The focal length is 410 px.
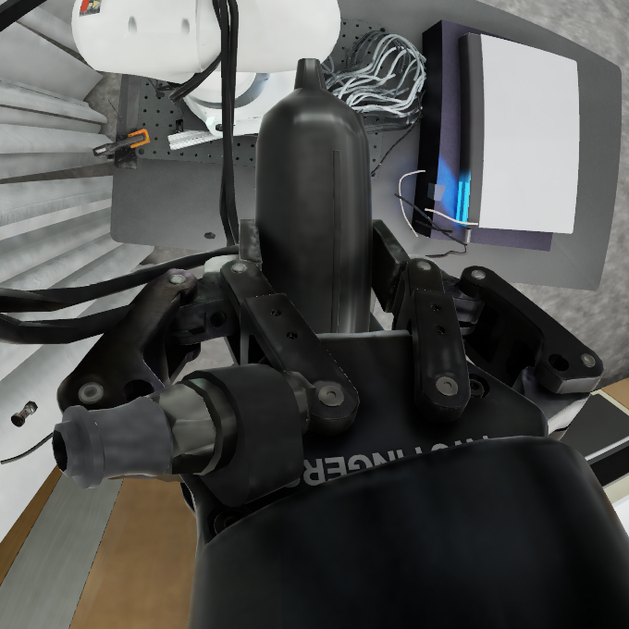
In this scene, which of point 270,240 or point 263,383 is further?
point 270,240

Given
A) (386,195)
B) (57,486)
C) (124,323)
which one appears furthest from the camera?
(57,486)

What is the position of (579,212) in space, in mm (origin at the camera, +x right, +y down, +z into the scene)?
(669, -216, 869)

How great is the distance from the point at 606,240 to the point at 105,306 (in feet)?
4.43

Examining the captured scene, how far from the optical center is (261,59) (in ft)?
1.00

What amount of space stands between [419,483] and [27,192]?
1003 mm

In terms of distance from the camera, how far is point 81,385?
77mm

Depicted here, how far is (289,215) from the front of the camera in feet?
0.46

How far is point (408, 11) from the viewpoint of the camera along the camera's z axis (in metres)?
0.66

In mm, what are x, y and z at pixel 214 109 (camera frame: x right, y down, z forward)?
(-138, -298, 538)

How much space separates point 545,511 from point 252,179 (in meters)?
0.75

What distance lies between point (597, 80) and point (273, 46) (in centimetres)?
96.0

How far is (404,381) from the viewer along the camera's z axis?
94 millimetres

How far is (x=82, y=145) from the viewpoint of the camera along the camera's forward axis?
99.3 cm

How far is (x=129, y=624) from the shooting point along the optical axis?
94.1 cm

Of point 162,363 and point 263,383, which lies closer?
point 263,383

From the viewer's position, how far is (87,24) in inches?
9.76
